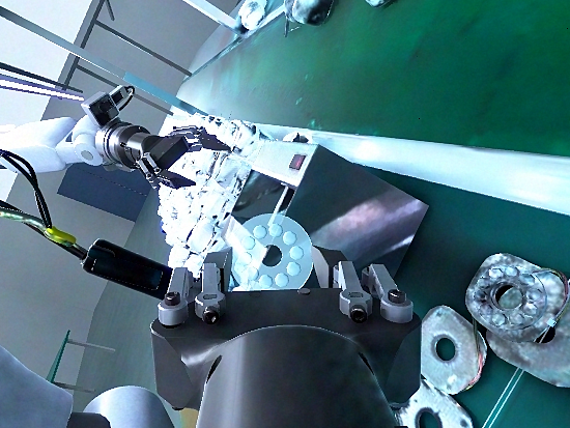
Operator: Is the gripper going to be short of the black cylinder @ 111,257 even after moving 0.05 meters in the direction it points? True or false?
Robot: true
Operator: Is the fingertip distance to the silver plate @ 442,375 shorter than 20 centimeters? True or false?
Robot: true
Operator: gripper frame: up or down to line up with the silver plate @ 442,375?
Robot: You'd move down.
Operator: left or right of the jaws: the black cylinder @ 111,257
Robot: The black cylinder @ 111,257? left.
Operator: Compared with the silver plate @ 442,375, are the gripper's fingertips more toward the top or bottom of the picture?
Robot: The gripper's fingertips are closer to the top edge than the silver plate @ 442,375.
